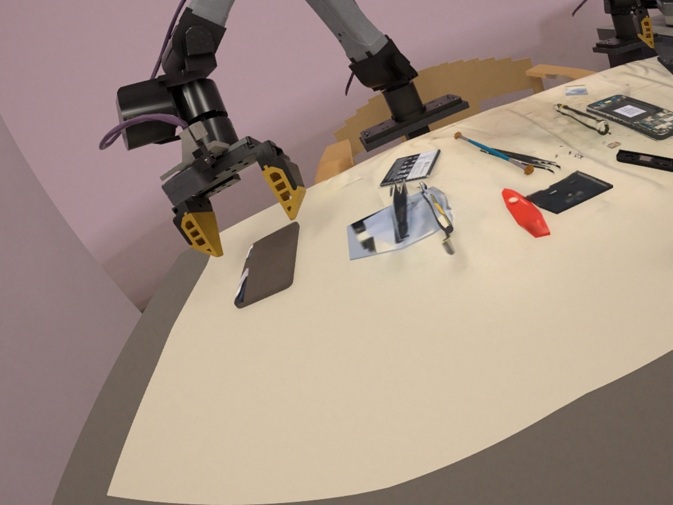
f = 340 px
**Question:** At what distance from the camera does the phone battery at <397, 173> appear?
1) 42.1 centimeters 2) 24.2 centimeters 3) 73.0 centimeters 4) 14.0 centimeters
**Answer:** 1

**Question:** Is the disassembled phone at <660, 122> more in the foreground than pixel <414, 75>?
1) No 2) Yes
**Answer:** 2

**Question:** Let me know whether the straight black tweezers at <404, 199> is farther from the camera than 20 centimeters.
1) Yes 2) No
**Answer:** 1

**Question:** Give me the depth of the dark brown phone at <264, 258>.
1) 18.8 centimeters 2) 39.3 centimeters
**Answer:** 2

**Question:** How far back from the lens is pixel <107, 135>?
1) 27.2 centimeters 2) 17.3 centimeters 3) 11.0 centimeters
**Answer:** 1

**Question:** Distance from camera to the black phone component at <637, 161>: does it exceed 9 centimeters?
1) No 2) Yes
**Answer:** 2

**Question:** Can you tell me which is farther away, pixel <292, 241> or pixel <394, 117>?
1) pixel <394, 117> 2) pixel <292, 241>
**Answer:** 1

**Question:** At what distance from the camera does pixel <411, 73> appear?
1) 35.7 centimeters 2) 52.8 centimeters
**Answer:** 2

